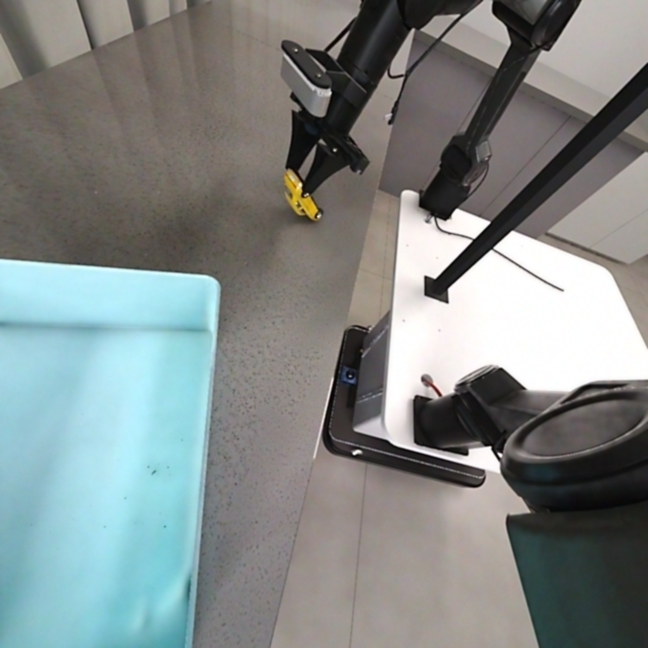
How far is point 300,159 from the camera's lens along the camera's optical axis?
0.42m

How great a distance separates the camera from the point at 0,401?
0.857 ft

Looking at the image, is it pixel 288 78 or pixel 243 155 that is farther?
pixel 243 155

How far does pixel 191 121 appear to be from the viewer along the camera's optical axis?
55.0cm

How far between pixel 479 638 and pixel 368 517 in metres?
0.52

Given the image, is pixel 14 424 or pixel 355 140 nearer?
pixel 14 424

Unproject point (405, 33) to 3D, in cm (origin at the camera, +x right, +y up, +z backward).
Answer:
(8.8, 31.3, -29.8)

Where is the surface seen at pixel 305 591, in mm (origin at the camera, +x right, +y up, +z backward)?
(-61, -871, -901)

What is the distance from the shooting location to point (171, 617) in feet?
0.74

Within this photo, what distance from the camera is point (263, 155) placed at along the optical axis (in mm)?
558

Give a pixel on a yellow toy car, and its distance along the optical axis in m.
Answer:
[295,180], 0.412 m

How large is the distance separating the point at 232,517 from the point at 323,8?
5.598 ft

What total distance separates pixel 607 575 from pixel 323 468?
1151mm

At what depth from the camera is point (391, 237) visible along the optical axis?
6.184 feet

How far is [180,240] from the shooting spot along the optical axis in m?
0.41

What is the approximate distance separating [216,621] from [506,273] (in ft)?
2.76

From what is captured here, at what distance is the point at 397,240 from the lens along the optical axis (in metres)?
0.67

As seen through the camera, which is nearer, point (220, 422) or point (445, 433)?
point (220, 422)
